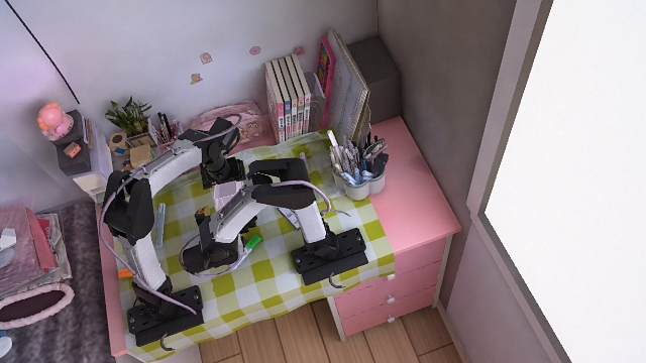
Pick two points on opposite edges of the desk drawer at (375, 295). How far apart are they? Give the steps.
Physical span: about 36.1 cm
Endpoints: (337, 310), (439, 272)
Apparent span = sqrt((439 - 337)^2 + (310 - 272)^2) = 109 px
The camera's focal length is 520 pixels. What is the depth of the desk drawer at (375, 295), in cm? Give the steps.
Depth = focal length * physical span / apparent span = 520 * 36.1 / 109 = 172.2 cm
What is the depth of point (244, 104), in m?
1.607
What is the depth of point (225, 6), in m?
1.318
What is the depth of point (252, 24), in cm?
139.1
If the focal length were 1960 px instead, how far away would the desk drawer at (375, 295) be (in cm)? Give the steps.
Depth = focal length * physical span / apparent span = 1960 * 36.1 / 109 = 649.1 cm
